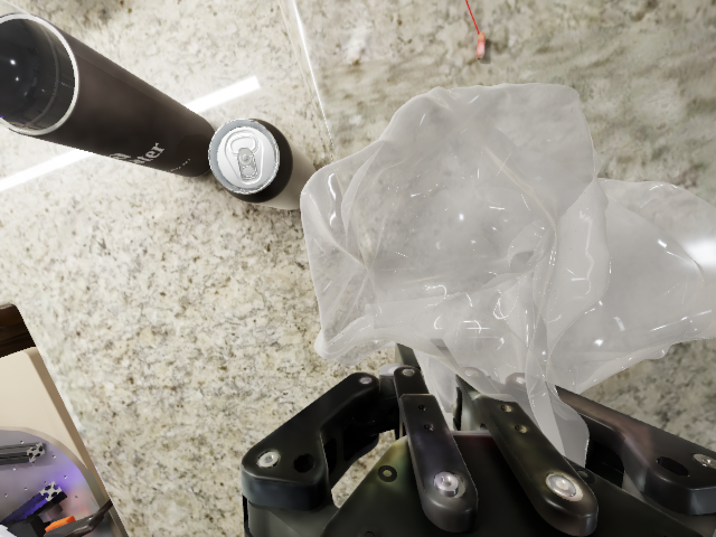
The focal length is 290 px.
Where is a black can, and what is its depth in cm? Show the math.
Pixel: (244, 169)
Opposite edges: (242, 201), (276, 127)
Apparent span = sqrt((276 - 242)**2 + (201 - 127)**2) = 81 px
True span ~ 6.3 cm
Distance = focal length * true span / apparent span = 290 * 6.3 / 81 = 22.6 cm
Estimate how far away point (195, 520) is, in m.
0.419
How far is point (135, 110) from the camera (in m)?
0.222
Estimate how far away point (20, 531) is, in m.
0.456
